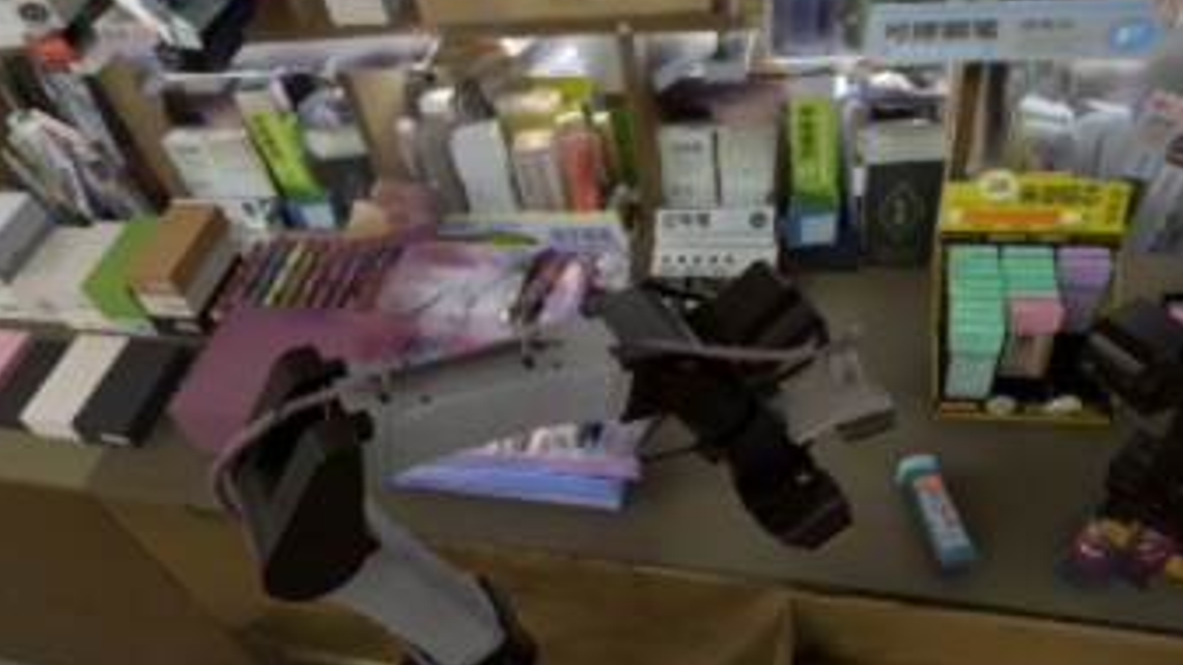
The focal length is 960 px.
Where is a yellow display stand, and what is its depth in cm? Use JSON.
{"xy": [1076, 218], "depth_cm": 92.9}
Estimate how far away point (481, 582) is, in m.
0.779
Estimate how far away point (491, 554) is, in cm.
101.8
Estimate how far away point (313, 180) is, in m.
1.282
